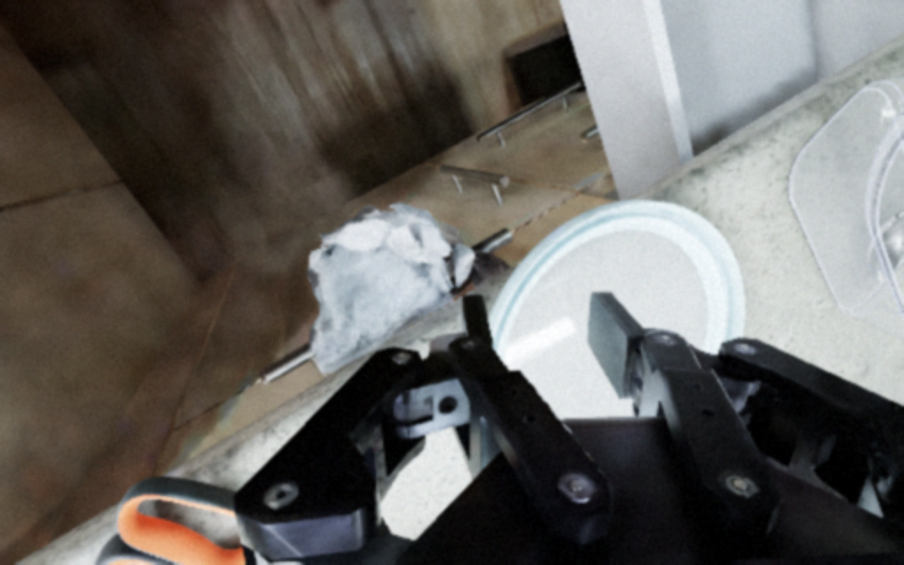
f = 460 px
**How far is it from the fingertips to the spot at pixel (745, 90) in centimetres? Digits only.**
41.3

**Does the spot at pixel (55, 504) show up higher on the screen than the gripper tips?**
no

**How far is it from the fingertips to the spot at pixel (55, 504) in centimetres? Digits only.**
39.7

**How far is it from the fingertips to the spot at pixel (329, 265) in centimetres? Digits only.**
22.4

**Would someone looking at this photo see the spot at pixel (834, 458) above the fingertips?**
no

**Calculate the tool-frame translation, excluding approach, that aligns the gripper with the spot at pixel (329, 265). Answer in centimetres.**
12.2 to the left, 3.9 down

